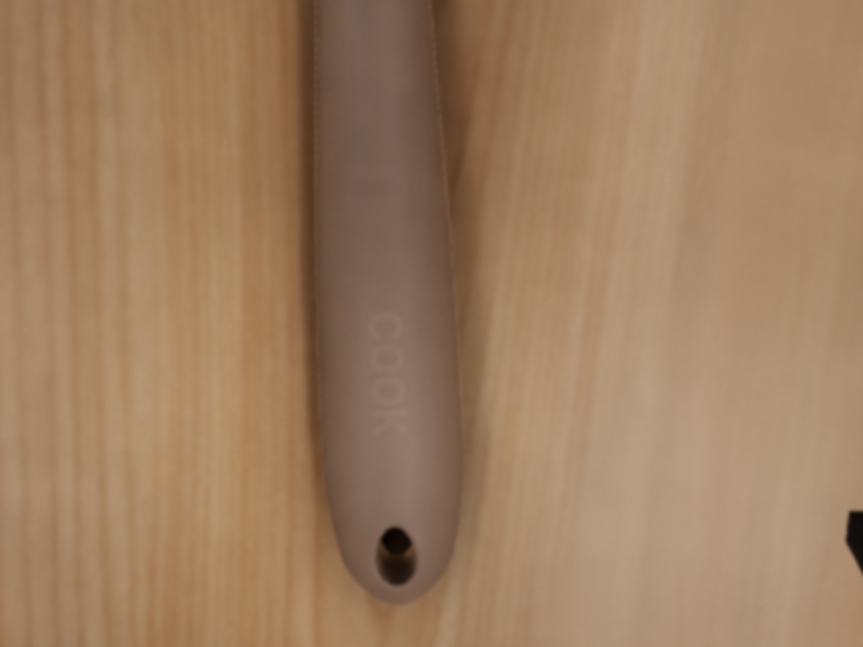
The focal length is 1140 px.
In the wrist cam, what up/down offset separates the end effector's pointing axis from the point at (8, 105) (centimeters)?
Up by 4 centimetres.
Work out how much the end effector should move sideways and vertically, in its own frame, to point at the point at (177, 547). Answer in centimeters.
Left by 4 centimetres; down by 4 centimetres.
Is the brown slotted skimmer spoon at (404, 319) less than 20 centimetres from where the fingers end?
Yep.
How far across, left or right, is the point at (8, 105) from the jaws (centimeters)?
Left by 6 centimetres.
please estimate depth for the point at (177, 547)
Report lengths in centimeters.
21 centimetres.
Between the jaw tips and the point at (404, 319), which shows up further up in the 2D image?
The point at (404, 319).
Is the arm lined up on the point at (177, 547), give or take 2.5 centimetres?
Nope.
